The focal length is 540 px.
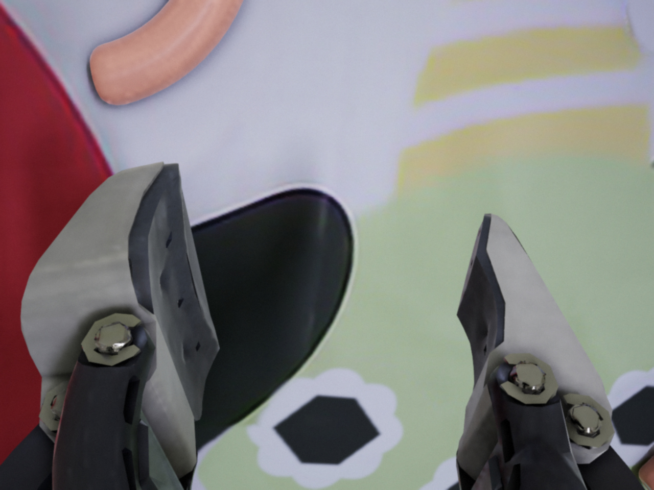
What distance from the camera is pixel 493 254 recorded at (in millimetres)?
108

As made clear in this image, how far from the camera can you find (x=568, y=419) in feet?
0.28

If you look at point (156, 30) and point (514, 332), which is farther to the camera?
point (156, 30)

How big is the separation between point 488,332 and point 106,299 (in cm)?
6.9

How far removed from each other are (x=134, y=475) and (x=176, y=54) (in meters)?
0.14

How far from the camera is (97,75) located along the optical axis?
166 mm

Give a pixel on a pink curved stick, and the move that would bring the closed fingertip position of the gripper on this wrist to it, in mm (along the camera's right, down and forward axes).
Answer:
[184,39], offset (-47, -55, 37)

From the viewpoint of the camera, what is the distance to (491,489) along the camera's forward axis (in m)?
0.07

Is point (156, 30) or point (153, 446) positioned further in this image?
point (156, 30)

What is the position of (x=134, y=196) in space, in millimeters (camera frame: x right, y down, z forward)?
(-32, -8, 90)

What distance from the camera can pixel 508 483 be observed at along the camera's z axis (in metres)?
0.07

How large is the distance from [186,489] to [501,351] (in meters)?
0.07

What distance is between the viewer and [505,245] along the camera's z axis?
11.0 centimetres

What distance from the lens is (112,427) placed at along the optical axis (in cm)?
6.9

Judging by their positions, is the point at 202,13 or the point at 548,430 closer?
the point at 548,430

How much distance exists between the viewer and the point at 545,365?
3.30 inches

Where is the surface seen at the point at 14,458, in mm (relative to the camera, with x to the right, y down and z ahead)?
(-49, 33, 85)

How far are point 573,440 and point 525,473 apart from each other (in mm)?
20
